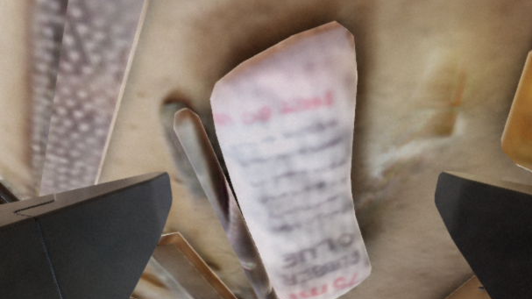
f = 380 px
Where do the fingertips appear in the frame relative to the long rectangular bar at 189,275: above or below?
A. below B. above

B. above

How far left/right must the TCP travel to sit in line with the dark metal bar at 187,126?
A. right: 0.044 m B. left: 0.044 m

B. left: 0.044 m

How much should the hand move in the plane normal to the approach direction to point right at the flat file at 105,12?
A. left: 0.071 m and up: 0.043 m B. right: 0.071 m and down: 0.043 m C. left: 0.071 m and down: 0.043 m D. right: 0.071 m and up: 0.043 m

A. left: 0.071 m and up: 0.043 m

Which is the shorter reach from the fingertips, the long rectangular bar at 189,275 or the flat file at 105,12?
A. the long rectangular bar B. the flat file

B. the flat file

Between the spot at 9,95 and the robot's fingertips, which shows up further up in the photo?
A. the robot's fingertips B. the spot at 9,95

B. the spot at 9,95

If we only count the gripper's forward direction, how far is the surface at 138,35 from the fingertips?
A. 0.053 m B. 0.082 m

A. 0.053 m

